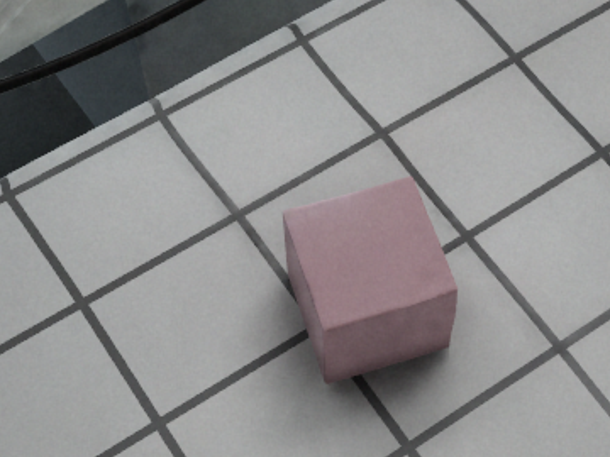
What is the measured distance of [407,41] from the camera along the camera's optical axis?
370 mm

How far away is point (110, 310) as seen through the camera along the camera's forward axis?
33.1 cm

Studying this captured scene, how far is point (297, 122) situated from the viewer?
1.173 feet

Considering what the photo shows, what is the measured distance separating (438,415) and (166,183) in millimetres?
99

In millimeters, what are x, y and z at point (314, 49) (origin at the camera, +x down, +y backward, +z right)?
(-53, -370, 3)

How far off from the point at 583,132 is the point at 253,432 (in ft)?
0.418

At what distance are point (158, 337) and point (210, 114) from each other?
0.230ft

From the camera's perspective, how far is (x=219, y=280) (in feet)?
1.098

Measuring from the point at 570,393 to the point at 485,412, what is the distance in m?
0.022

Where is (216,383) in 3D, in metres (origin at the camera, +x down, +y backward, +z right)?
(0.039, -0.321, -0.022)

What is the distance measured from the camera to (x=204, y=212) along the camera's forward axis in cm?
34.4

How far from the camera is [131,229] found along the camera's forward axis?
34.2 cm

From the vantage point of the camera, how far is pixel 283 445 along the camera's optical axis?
312 mm

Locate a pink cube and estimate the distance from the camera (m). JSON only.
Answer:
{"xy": [349, 307], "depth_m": 0.294}

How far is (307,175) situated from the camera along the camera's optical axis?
1.146 ft
